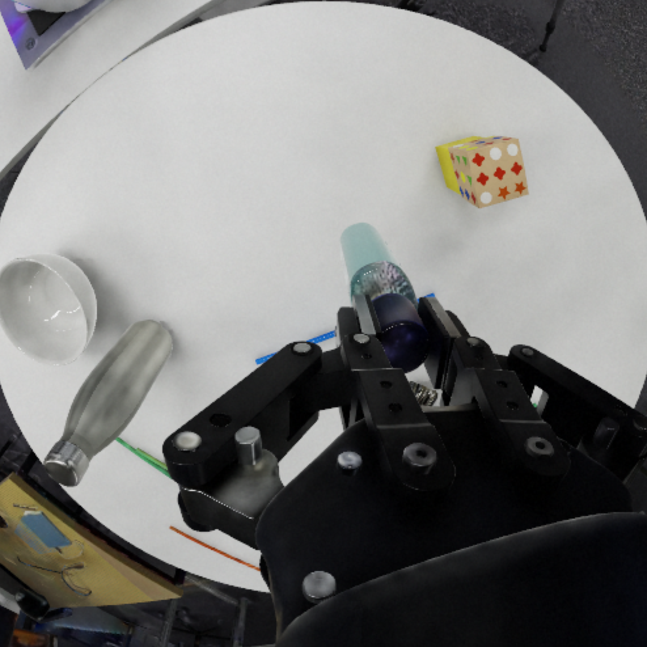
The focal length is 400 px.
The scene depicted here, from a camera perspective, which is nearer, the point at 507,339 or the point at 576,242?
the point at 576,242

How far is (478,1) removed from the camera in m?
0.848

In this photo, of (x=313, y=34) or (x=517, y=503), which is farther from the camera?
(x=313, y=34)

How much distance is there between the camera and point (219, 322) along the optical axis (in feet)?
1.653

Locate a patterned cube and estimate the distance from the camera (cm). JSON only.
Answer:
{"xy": [483, 181], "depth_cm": 32.2}

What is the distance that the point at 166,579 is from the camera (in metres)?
0.940

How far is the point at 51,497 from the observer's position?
791 millimetres

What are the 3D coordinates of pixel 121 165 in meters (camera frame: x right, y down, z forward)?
(-0.236, -0.185, 0.403)

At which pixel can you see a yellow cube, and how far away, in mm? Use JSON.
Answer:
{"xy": [444, 164], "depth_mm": 394}

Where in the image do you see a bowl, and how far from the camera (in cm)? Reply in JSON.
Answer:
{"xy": [24, 290], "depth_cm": 44.3}

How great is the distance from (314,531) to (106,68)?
1.640 feet

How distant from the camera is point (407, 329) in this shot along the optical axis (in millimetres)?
144

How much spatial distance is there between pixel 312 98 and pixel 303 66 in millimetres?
38

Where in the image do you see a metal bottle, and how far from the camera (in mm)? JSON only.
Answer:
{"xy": [105, 415], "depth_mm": 344}

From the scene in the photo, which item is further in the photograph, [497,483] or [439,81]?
[439,81]

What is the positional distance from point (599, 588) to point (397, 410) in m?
0.060

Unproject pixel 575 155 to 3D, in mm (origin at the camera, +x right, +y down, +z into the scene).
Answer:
(317, -204, 401)

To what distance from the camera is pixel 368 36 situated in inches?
13.59

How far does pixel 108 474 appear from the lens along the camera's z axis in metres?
0.660

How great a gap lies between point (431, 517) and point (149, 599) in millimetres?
1335

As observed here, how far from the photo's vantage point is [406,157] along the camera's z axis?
0.410 meters
